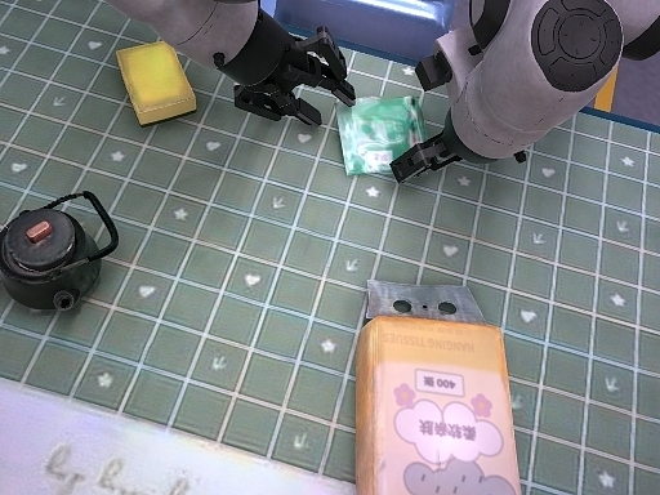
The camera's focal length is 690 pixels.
The depth of the yellow sponge at column 154, row 85 is 80.4 centimetres.
The depth of the dark grey pot lid at column 31, row 245 is 63.4 centimetres.
The depth of point column 19, row 218 is 64.8 centimetres.
The depth of the orange pack at column 441, row 432 is 60.9 centimetres.
